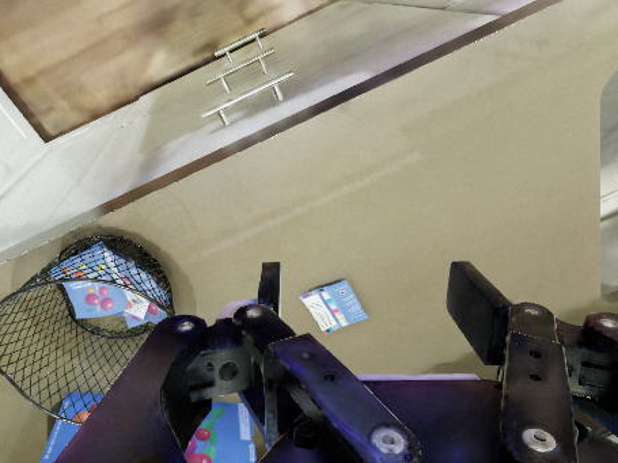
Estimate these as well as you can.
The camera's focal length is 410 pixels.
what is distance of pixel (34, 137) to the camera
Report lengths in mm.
1086 mm

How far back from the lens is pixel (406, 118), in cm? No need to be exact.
44 cm

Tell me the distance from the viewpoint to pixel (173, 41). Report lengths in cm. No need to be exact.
117 cm

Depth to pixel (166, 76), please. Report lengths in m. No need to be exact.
1.21 m

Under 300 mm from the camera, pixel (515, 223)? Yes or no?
No

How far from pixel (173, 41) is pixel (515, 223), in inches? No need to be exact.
41 in

